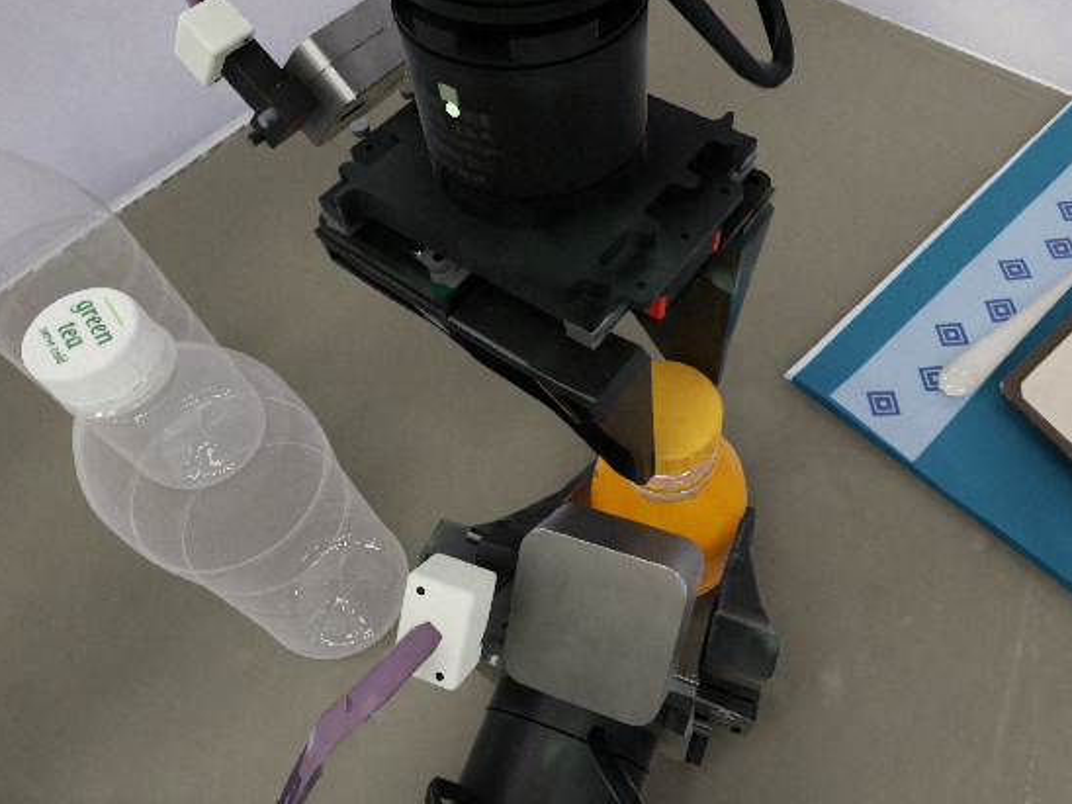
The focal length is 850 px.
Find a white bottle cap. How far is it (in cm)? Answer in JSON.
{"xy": [114, 335], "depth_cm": 21.6}
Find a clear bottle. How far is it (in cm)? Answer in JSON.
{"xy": [251, 531], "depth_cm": 26.0}
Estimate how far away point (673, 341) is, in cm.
29.4
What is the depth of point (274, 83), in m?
0.257
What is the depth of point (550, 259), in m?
0.208
